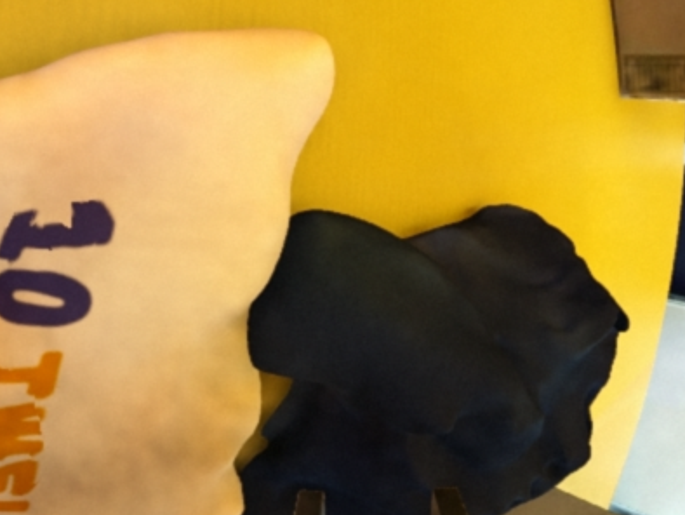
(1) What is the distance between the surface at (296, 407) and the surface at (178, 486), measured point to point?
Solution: 75 mm.
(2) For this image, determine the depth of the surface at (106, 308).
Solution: 156 mm.
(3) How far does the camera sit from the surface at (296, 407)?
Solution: 248 mm.
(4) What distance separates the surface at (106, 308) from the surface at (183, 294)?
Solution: 28 mm.
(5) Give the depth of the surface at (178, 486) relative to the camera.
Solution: 195 mm.
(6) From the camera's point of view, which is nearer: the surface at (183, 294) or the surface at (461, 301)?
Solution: The surface at (183, 294).
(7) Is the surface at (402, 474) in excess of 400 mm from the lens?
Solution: No.
